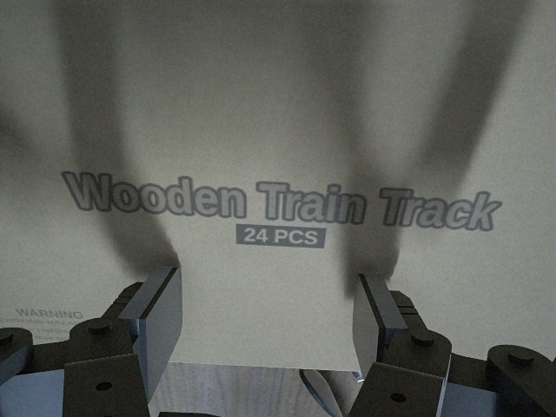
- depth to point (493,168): 0.129 m.
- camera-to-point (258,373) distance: 0.362 m.
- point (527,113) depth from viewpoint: 0.119 m.
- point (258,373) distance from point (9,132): 0.276 m.
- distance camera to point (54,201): 0.140 m.
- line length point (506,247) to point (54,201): 0.126 m.
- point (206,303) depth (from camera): 0.165 m.
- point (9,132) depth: 0.127 m.
